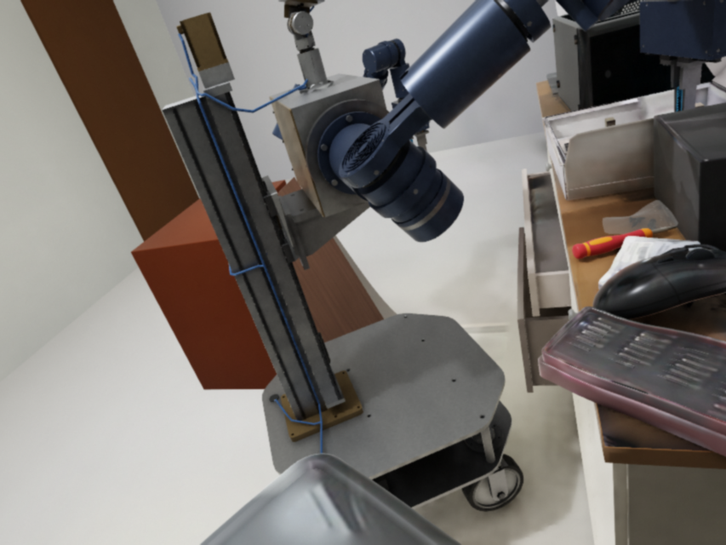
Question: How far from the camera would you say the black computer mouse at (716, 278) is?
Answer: 0.42 meters.

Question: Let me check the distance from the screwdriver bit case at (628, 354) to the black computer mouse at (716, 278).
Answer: 0.10 meters.

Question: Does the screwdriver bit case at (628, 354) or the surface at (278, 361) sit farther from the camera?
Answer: The surface at (278, 361).

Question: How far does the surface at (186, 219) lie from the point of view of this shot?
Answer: 2.02 meters.

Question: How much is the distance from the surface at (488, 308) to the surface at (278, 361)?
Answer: 1.26 meters.

